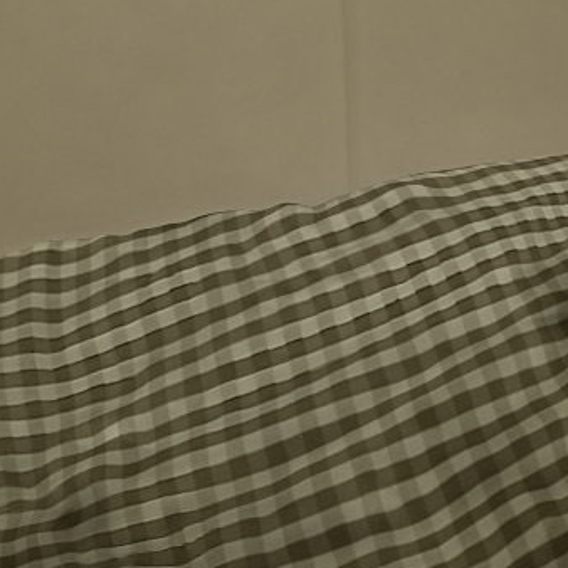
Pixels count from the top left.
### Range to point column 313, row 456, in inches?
about 9in

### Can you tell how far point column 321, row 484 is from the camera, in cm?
about 22cm

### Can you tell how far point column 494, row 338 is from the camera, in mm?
about 241mm

